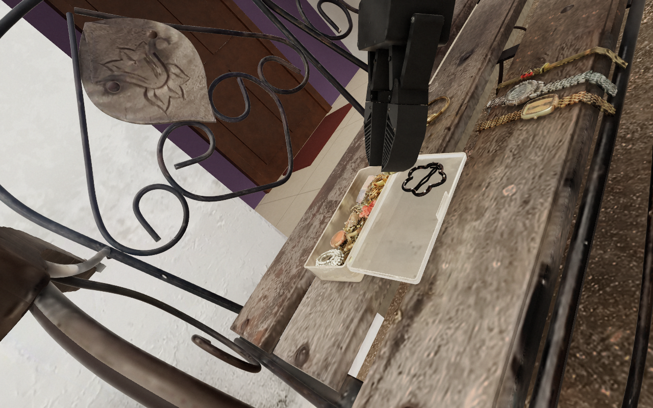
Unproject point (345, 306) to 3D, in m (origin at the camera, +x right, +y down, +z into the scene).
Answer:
(0.018, 0.098, 0.338)

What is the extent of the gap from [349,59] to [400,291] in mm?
633

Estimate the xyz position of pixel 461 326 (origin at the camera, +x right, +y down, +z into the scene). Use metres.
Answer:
(0.091, 0.082, 0.239)

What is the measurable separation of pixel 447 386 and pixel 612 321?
0.56m

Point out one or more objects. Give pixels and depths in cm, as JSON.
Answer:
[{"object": "silver rhinestone bracelet", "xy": [338, 260], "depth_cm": 36.8}, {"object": "black flower clip", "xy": [421, 167], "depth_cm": 37.7}, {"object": "gold watch", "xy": [540, 110], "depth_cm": 32.6}, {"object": "flat gold bracelet", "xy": [526, 76], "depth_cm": 38.2}, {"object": "silver watch", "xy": [514, 100], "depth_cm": 36.1}]

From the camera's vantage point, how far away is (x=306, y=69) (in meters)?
0.66

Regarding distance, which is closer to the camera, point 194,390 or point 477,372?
point 194,390

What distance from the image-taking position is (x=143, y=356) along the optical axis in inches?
3.24

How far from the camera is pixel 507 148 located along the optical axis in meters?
0.33

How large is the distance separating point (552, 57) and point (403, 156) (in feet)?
0.72

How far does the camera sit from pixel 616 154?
31.34 inches

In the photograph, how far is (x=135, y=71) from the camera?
530 mm

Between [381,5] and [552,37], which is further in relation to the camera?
[552,37]

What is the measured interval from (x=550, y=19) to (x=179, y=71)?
0.52m

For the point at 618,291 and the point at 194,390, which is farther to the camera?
the point at 618,291

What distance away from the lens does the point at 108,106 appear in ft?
1.67

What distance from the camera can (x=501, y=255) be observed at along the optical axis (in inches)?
10.02

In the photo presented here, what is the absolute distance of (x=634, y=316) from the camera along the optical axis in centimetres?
57.4
